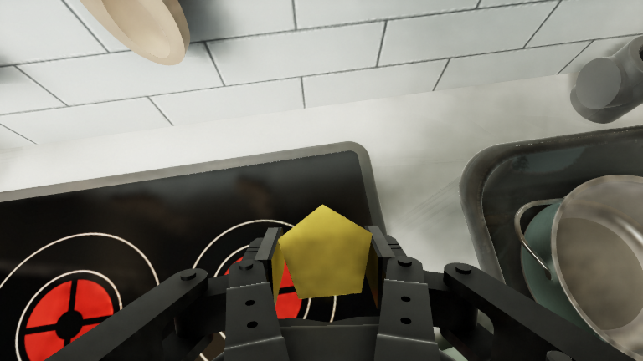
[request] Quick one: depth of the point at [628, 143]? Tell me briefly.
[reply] The point at [628, 143] is at a depth of 22.4 cm.
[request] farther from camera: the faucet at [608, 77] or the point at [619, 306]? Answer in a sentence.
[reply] Out of the faucet at [608, 77] and the point at [619, 306], the one further from the camera is the point at [619, 306].
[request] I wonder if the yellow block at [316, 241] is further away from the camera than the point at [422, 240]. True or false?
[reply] False
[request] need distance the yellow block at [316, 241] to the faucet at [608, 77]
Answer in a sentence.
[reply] distance from the yellow block at [316, 241] to the faucet at [608, 77] is roughly 21.8 cm
